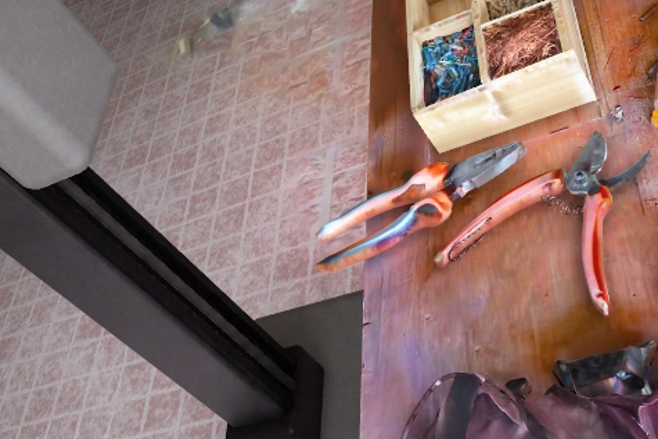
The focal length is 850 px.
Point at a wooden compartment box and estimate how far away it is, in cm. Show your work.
Location: (557, 85)
Opposite edges: (407, 45), (569, 1)
Size in pixels = √((569 - 407)² + (45 - 1)²) = 168 px
Actual size ≈ 14.1 cm
Depth = focal length × actual size / size in pixels = 850 × 14.1 / 168 = 71.3 cm
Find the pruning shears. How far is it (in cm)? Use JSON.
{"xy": [585, 186], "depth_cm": 63.0}
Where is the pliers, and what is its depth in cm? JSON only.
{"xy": [424, 187], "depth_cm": 70.4}
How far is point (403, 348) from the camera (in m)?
0.643
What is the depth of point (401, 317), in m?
0.662
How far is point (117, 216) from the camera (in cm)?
107.1
